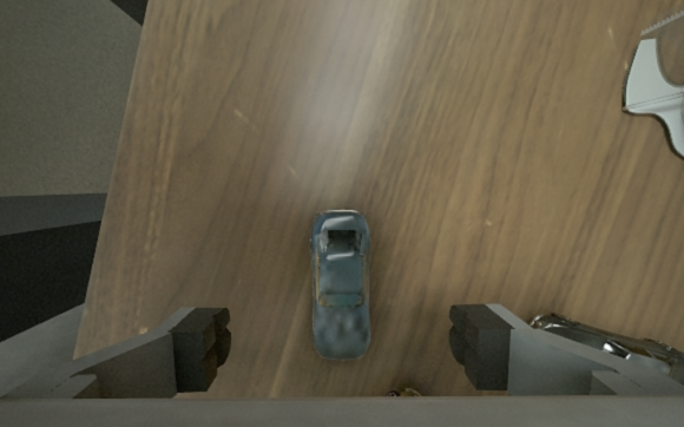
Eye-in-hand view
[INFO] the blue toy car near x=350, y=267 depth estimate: 4.4 inches.
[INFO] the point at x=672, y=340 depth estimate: 5.5 inches.
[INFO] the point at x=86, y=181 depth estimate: 38.1 inches.
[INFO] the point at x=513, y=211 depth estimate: 5.1 inches.
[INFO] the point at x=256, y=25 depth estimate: 4.6 inches.
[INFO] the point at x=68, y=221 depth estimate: 13.9 inches.
